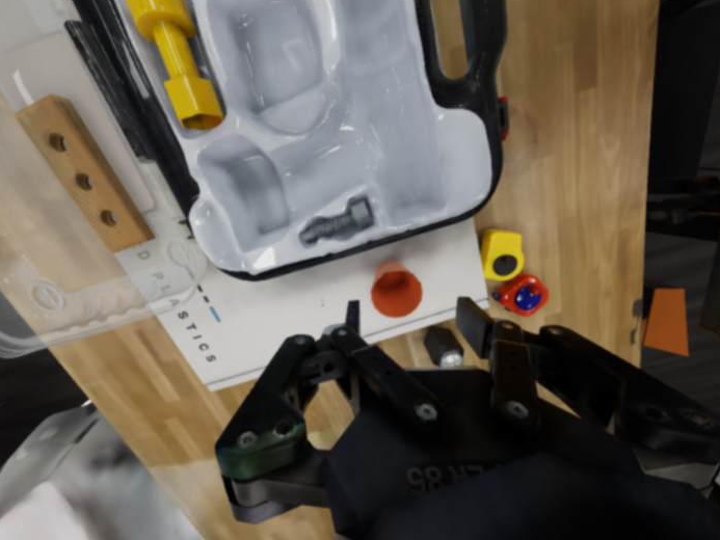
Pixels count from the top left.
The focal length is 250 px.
Between the grey toy bolt near 362,215 and the yellow tape measure near 510,258, the lens is nearest to the grey toy bolt.
Ranking pixel 249,460 and the brown wooden block near 99,203 by depth, the farther comes out as the brown wooden block near 99,203.
The range from the camera to the red tape measure near 523,290 is 13.4 inches.
